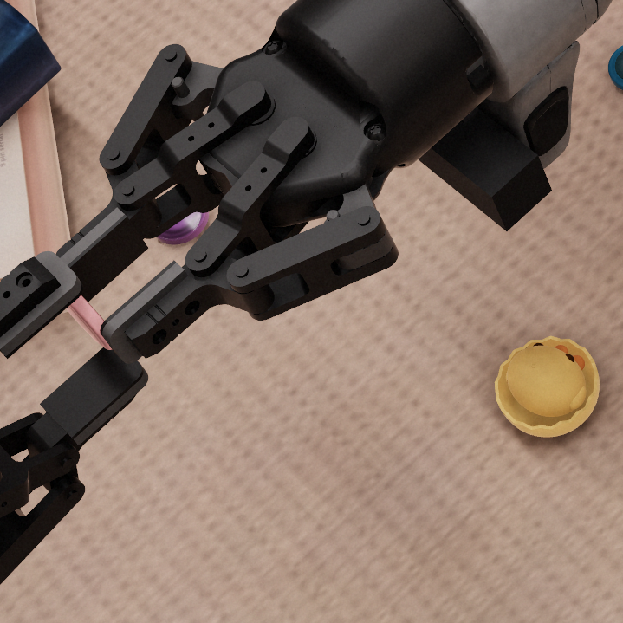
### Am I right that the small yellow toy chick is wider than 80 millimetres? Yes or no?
no

